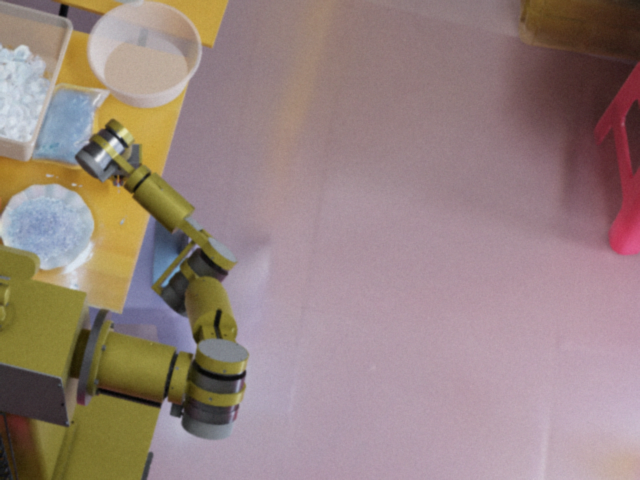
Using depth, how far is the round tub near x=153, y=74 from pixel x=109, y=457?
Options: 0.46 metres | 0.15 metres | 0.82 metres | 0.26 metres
0.82 metres

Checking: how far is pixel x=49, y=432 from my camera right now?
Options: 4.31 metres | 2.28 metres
4.31 metres

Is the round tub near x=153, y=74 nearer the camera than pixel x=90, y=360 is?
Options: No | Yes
No

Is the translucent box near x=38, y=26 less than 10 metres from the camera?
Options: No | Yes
Yes

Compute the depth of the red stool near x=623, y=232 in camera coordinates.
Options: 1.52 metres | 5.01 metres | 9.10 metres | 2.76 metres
5.01 metres

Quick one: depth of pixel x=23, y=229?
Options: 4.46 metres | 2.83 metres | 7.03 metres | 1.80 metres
4.46 metres

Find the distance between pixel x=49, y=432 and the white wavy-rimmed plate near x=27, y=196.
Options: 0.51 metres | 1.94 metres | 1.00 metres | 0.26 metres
0.51 metres

